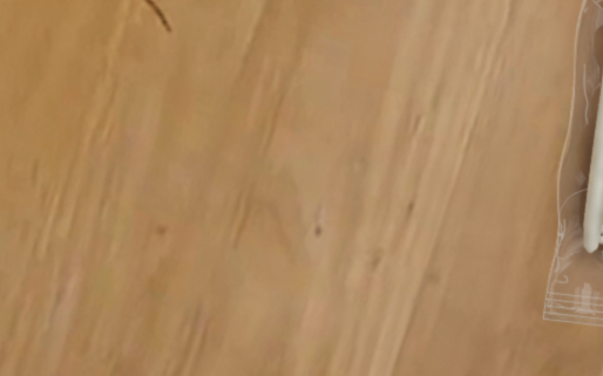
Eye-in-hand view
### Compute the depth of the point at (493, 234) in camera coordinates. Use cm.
22.8 cm, roughly.

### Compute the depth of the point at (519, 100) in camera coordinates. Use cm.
23.2 cm, roughly.

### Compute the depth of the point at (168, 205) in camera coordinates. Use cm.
23.1 cm, roughly.

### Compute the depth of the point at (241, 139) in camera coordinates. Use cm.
23.2 cm, roughly.

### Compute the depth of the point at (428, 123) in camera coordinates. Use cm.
23.2 cm, roughly.

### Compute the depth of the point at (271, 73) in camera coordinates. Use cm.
23.4 cm, roughly.

